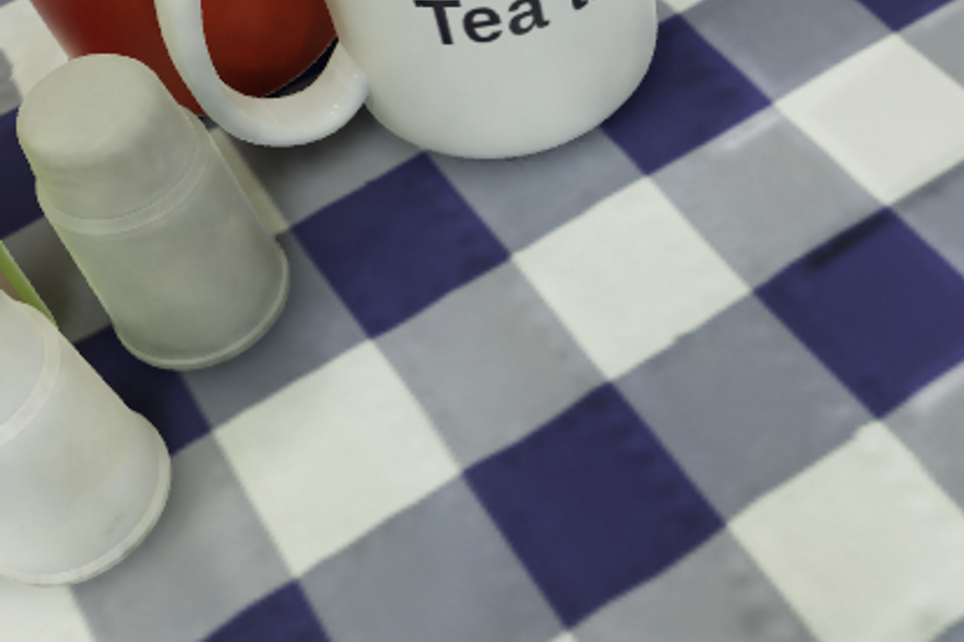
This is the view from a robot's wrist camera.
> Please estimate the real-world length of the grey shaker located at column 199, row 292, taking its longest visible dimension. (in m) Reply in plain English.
Taking its longest dimension, the grey shaker located at column 199, row 292 measures about 0.077 meters.
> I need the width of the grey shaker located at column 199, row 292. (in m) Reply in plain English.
The estimated width of the grey shaker located at column 199, row 292 is 0.037 meters.
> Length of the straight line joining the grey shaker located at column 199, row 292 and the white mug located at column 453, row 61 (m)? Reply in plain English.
The 3D distance between the grey shaker located at column 199, row 292 and the white mug located at column 453, row 61 comes to 0.078 meters.
